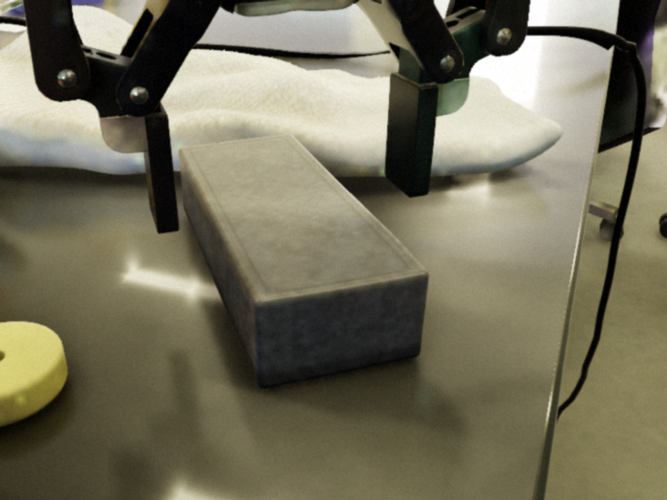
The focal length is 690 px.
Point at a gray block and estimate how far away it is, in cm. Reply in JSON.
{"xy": [277, 282], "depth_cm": 18.3}
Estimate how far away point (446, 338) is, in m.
0.208
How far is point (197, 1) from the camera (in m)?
0.177
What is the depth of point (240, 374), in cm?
19.7
